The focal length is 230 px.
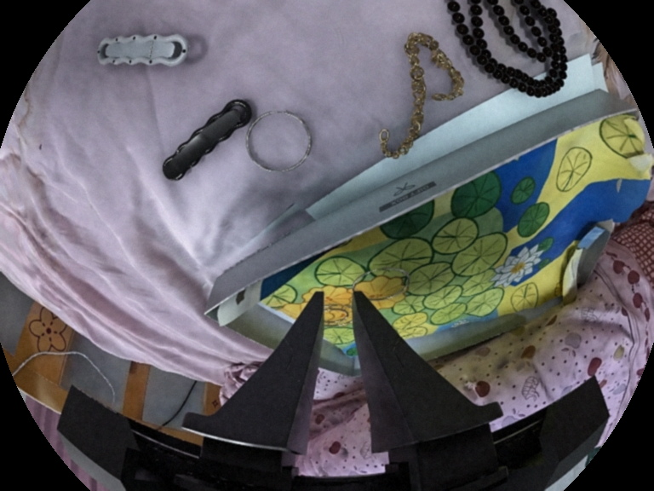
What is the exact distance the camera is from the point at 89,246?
0.136m

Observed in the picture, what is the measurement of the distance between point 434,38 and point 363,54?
3.6cm

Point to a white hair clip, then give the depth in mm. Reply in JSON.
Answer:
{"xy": [168, 49], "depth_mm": 59}

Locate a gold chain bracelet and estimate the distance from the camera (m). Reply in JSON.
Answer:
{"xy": [444, 66], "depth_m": 0.075}

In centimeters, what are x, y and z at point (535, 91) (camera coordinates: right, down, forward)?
(10.7, -7.9, 6.8)

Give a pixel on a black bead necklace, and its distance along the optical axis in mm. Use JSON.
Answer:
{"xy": [488, 62], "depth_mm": 68}

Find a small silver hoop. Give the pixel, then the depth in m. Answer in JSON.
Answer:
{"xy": [309, 132], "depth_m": 0.104}

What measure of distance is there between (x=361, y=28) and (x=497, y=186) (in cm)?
12.3

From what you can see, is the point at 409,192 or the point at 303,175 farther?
the point at 303,175

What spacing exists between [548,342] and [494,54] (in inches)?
10.61

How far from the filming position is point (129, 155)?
0.323 ft

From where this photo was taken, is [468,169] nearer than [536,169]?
Yes

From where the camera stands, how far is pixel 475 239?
0.158 meters

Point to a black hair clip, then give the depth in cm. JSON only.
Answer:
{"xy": [183, 158], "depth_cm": 9.8}

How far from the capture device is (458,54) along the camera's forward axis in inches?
2.95

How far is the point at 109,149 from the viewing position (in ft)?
0.309

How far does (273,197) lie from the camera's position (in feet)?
0.456

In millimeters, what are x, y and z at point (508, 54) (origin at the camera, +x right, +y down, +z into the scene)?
(95, -100, 67)

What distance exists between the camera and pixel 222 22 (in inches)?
2.44

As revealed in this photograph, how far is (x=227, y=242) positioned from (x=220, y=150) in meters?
0.074

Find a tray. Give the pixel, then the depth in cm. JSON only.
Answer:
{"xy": [487, 259], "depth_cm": 17.5}

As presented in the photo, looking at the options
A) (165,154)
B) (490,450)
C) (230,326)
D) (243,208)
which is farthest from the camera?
(230,326)

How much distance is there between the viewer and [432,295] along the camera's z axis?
21.3 centimetres
